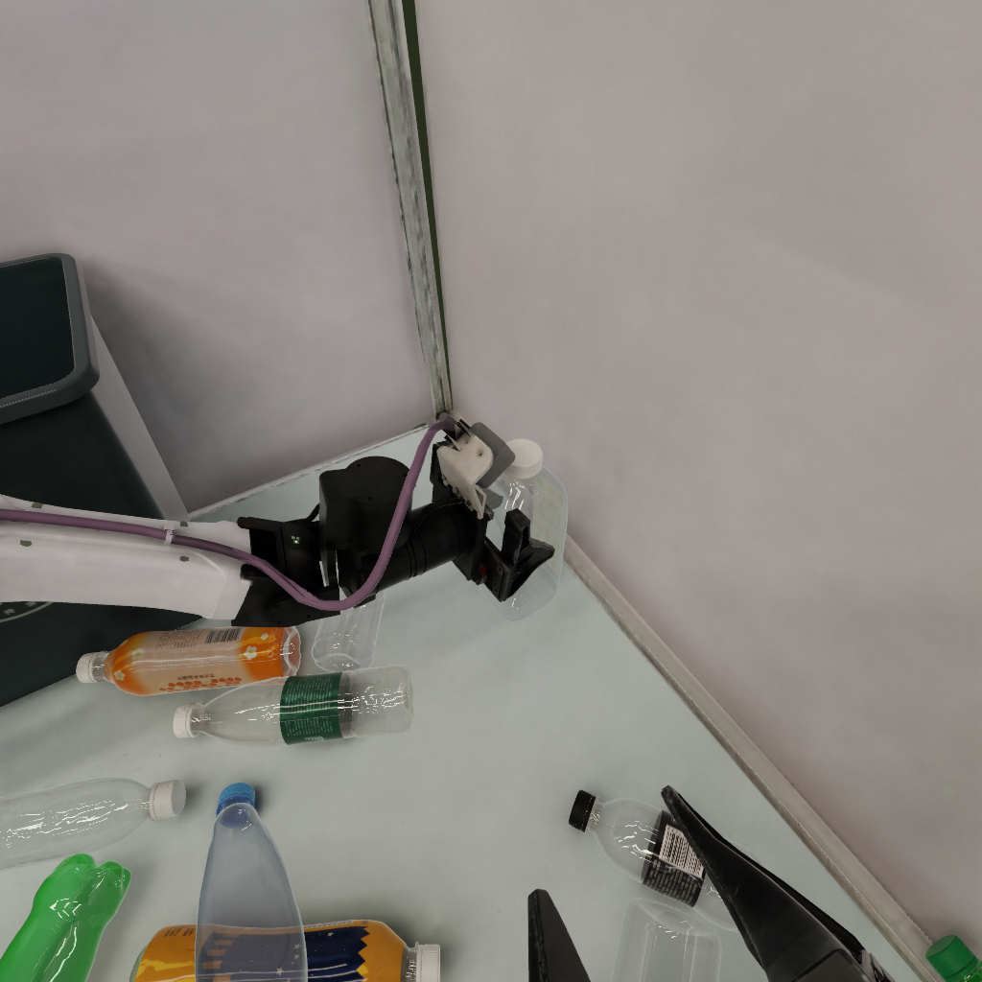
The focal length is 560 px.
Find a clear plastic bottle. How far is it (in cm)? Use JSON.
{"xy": [231, 718], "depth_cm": 53.3}
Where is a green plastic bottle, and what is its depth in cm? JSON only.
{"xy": [53, 953], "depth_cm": 41.6}
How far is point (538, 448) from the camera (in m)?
0.534
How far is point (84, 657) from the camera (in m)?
0.590
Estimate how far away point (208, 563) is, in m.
0.402
